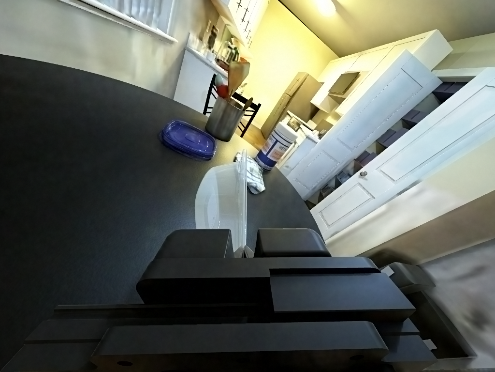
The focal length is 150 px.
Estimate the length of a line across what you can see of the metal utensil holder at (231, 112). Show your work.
Physical size: about 20.8 cm
Edge pixels: (214, 137), (233, 99)
Apparent size = sqrt((233 - 214)^2 + (137 - 99)^2) = 42 px
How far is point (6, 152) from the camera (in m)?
0.235
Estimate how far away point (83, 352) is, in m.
0.028
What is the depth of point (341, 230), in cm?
173.5
